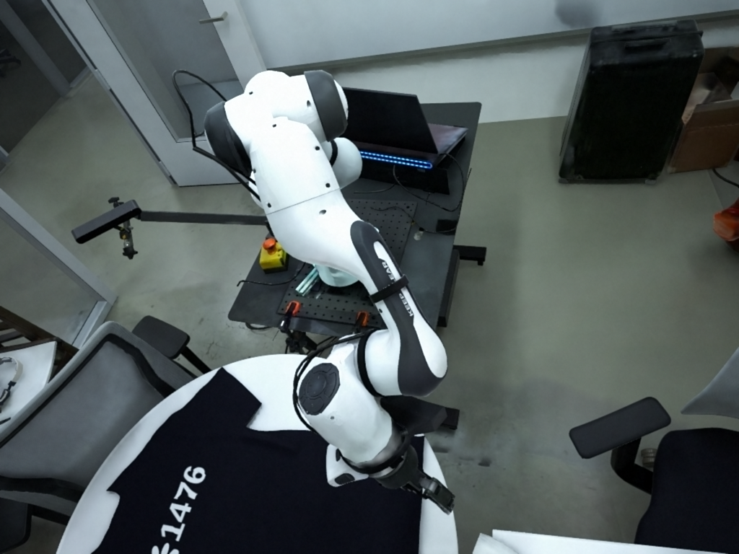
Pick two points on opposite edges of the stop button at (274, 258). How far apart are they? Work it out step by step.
Actual size ≈ 10.7 cm
Edge pixels: (274, 239), (274, 273)
Size in the image = 273 − 239 = 34 px
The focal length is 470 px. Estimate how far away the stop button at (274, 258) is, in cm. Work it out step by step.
Depth = focal length × actual size ÷ size in the image = 470 × 10.7 ÷ 34 = 147.9 cm
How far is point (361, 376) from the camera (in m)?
0.657
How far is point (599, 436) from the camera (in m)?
1.049
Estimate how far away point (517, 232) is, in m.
2.314
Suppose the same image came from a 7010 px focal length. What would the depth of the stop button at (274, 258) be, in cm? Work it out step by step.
Depth = focal length × actual size ÷ size in the image = 7010 × 10.7 ÷ 34 = 2206.1 cm
